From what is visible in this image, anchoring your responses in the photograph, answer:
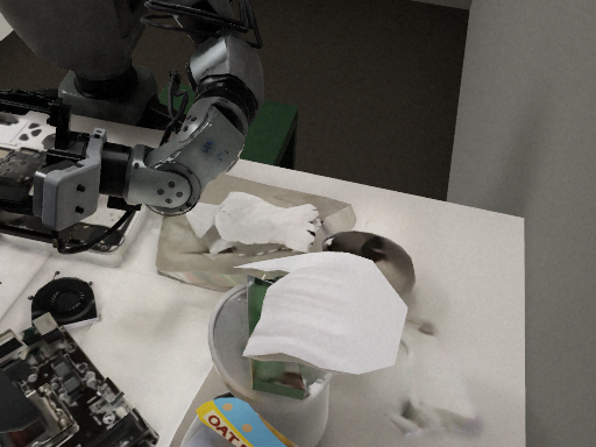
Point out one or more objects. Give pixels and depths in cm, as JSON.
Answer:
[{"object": "blue yellow packet", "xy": [214, 414], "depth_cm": 44.8}, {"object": "crumpled white sheet", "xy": [295, 226], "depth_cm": 67.5}, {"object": "black laptop blower fan", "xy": [63, 304], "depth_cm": 65.5}]

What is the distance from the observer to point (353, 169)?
1.963 m

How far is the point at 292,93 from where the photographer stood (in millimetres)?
2235

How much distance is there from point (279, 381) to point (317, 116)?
5.755 feet

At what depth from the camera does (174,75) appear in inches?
25.52

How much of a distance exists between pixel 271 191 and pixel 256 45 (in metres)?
0.191

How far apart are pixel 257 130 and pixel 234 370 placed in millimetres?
905

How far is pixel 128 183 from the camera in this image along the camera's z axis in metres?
0.546

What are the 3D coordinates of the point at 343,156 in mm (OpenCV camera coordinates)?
(151, -220, 2004)

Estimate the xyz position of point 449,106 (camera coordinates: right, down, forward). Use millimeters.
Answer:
(556, -428, 2229)

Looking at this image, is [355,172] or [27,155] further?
[355,172]

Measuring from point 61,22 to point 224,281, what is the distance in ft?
1.267

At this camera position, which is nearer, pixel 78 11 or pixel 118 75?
pixel 78 11

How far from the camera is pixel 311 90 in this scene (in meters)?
2.256

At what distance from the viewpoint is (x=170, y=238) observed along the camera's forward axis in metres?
0.722

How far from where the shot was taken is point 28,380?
1.936 ft

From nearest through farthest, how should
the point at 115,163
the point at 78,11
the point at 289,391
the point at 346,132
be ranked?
1. the point at 289,391
2. the point at 115,163
3. the point at 78,11
4. the point at 346,132

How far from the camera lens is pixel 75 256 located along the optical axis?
70.7cm
